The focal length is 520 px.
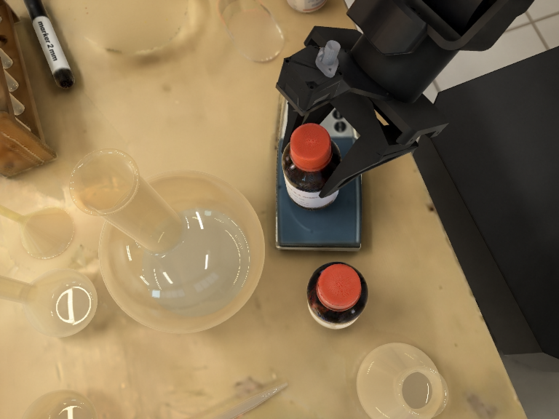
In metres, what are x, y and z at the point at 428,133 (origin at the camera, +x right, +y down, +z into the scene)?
(0.104, -0.053, 0.360)

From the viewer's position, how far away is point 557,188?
3.301 ft

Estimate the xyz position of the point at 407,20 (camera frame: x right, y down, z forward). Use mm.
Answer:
(75, -111, 302)

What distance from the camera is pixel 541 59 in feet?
3.58

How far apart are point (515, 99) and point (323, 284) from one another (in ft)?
2.94

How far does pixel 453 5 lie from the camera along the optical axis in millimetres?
295

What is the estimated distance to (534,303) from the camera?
37.27 inches

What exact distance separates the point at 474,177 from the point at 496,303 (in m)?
0.26

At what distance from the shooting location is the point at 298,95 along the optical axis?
0.28 meters

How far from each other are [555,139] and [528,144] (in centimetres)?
5.6

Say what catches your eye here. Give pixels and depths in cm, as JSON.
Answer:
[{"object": "large round glass flask", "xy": [210, 260], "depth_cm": 35.5}, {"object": "clear funnel", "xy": [40, 230], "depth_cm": 45.1}, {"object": "empty conical flask", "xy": [379, 381], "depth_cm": 36.8}]

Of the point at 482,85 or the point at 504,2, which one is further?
the point at 482,85

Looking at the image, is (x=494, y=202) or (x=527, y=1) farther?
(x=494, y=202)

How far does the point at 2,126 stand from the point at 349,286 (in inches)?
12.39

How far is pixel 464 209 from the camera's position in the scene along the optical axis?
3.373ft

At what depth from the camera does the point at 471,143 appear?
104.6 cm

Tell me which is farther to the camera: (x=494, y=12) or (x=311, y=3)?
(x=311, y=3)

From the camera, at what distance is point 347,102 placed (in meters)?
0.34
